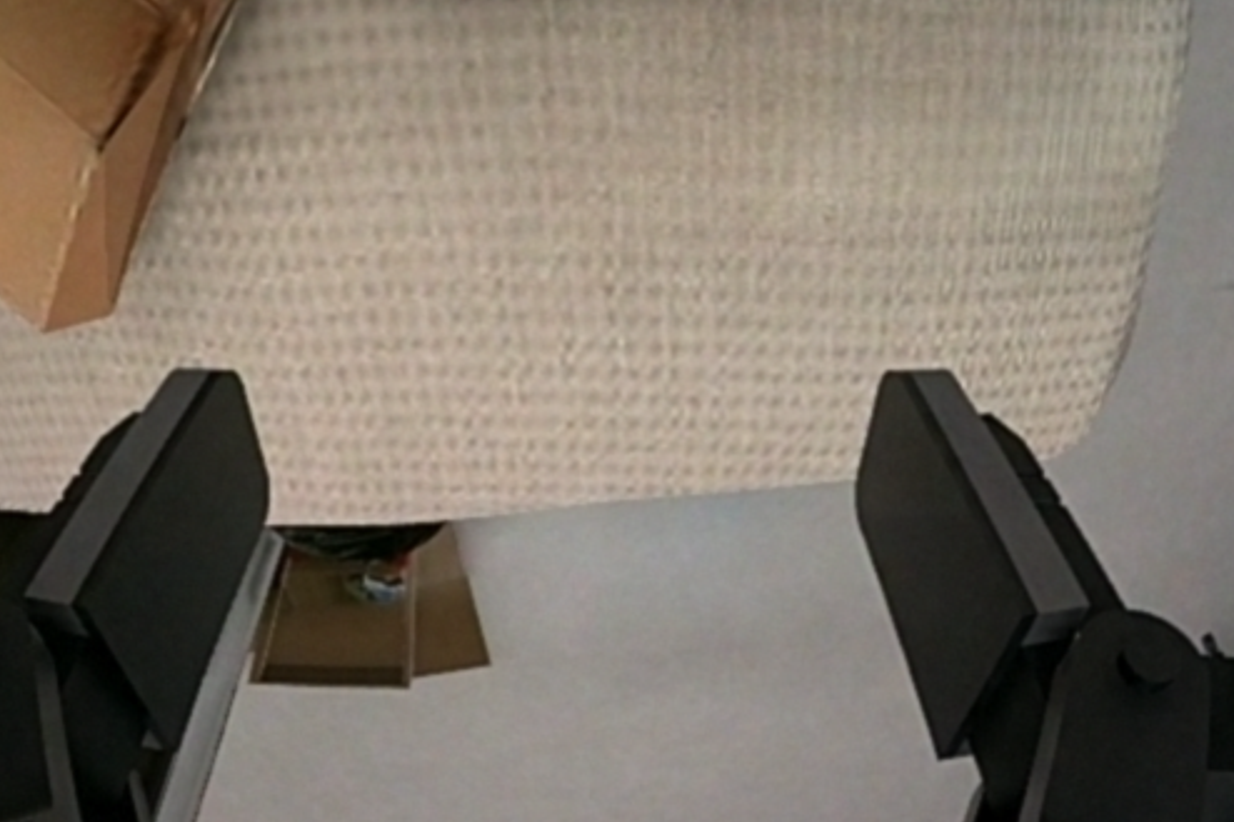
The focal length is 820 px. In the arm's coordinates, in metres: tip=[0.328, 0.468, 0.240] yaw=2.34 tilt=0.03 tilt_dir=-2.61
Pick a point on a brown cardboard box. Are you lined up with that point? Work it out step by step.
Brown cardboard box: pixel (36, 76)
Where the gripper would land: (570, 77)
Gap right in the image ≈ -0.149 m
Gap up in the image ≈ 0.024 m
Image right, in the arm's axes = (cos(yaw), sin(yaw)) = (cos(2.34), sin(2.34)) = (-0.696, 0.718)
Image up, in the arm's axes = (-sin(yaw), cos(yaw)) = (-0.718, -0.696)
Move = gap right × image right + gap up × image up = -0.149 × (-0.696, 0.718) + 0.024 × (-0.718, -0.696) = (0.086, -0.124) m
Target = tip + move = (0.328, 0.468) + (0.086, -0.124) = (0.414, 0.344) m
Length of the move = √(0.086² + (-0.124)²) = 0.151 m
Lined up (within 0.02 m)? 0.151 ≥ 0.02, so no
